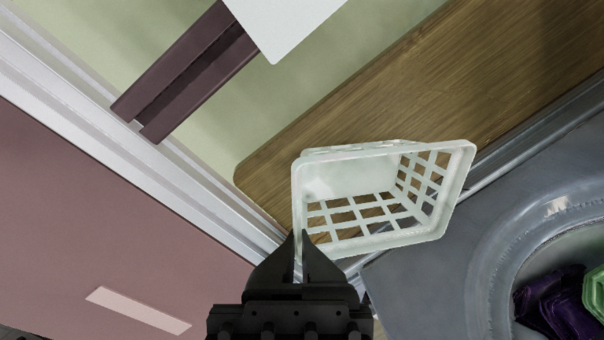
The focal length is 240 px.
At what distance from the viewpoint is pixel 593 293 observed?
0.200m

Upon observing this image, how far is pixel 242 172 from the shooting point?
0.252m

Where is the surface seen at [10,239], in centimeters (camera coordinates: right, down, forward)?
(-46.9, 11.2, 38.0)

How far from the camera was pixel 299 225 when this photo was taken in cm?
19.4

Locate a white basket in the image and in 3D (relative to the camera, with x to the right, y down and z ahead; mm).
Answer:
(359, 162), at (59, -8, 243)

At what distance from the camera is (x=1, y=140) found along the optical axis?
31.3 centimetres

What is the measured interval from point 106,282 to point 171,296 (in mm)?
120

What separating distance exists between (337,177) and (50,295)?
0.594 meters

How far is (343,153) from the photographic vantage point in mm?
168

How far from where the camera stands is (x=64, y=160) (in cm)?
33.8

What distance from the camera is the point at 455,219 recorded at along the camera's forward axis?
264 millimetres

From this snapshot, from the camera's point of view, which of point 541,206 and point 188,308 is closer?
point 541,206

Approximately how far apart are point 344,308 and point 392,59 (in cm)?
21.5

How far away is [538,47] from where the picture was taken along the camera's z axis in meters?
0.243

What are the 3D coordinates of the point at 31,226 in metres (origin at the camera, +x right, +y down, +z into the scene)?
(-0.430, 0.089, 0.375)

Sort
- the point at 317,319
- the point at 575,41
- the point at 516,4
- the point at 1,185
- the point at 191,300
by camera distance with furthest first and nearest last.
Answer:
the point at 191,300 > the point at 1,185 > the point at 575,41 > the point at 516,4 > the point at 317,319

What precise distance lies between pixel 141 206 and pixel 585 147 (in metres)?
0.576

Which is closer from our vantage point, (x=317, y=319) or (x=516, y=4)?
(x=317, y=319)
